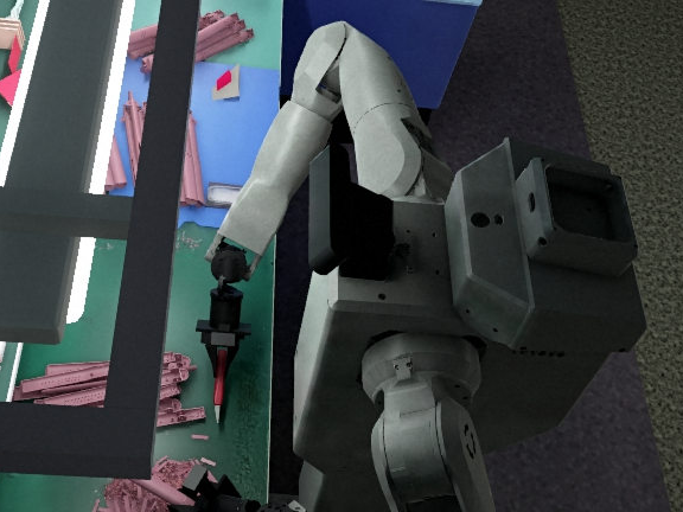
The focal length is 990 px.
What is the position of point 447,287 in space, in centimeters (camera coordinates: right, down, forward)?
(13.3, 3.9, 124.4)

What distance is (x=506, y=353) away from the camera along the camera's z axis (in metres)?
1.297

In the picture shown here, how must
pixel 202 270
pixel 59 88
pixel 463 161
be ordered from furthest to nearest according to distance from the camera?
pixel 463 161, pixel 202 270, pixel 59 88

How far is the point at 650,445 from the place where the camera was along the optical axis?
3.028m

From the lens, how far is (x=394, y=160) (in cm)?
145.6

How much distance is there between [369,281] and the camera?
123.2 cm

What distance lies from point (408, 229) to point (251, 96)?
1.185 metres

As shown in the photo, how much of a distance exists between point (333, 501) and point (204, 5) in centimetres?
142.3

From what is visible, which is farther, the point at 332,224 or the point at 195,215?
the point at 195,215

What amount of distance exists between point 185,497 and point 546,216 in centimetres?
82.8

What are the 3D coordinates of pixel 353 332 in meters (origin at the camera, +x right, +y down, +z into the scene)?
(0.016, 0.097, 1.251)

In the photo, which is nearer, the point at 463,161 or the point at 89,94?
the point at 89,94

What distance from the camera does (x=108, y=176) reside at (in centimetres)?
214.0

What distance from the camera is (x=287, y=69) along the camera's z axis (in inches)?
128.57

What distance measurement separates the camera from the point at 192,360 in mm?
1929

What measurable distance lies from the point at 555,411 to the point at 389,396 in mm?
316

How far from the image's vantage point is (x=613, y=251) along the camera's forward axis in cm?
117.0
